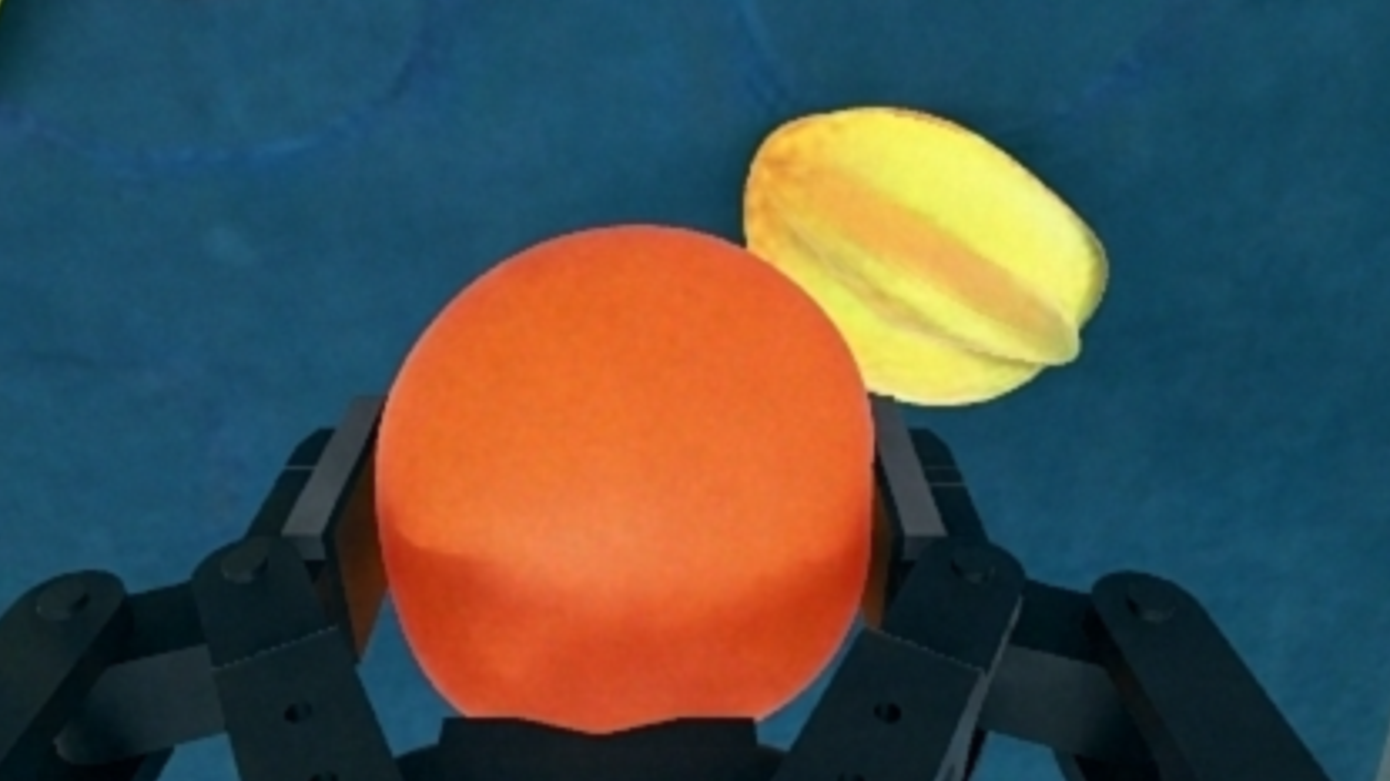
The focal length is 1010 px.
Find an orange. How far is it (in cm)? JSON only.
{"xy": [701, 497], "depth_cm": 11.6}
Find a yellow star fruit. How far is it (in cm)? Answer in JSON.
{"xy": [906, 286], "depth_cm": 22.7}
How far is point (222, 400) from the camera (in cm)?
31.5
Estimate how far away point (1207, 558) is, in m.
0.348
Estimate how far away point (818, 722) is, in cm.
9.1
